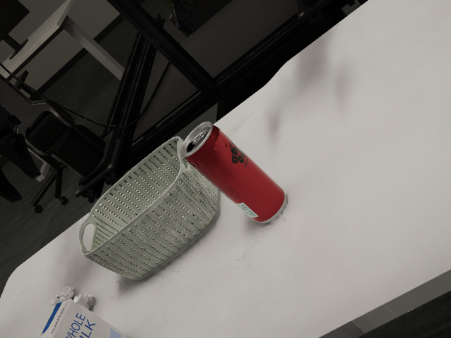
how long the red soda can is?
153 millimetres

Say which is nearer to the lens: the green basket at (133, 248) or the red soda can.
The red soda can

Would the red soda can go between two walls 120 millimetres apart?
Yes

